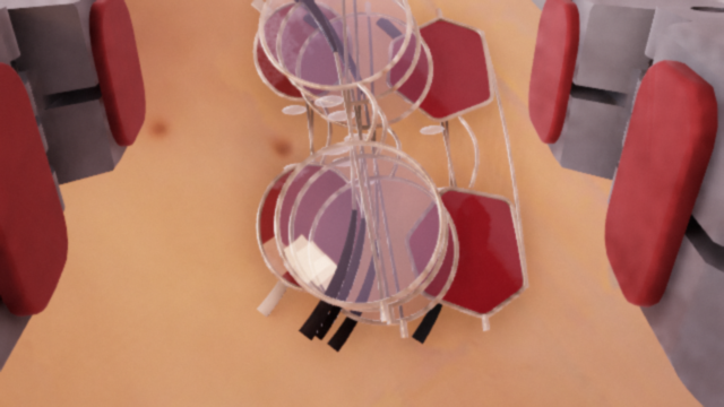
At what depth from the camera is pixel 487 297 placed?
0.623 ft

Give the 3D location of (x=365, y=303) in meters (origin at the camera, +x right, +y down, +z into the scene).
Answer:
(0.001, 0.029, 0.155)

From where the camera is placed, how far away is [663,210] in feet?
0.210

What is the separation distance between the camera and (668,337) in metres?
0.066

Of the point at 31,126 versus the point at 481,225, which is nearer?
the point at 31,126

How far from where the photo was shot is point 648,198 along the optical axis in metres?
0.069

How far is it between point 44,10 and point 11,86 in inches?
1.43

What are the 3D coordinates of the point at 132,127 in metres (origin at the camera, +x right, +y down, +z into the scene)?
(-0.053, -0.018, 0.124)

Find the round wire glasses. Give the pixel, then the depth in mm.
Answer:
[352,247], 156 mm

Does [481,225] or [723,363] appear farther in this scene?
[481,225]

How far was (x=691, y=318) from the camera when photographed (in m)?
0.062

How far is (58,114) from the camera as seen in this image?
104mm

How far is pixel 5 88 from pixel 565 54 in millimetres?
97

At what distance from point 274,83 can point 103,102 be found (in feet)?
0.331

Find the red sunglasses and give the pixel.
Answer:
[483, 251]

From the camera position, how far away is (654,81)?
70mm

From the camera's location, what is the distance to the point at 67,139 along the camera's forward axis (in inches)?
4.22

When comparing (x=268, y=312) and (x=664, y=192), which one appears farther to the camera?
(x=268, y=312)
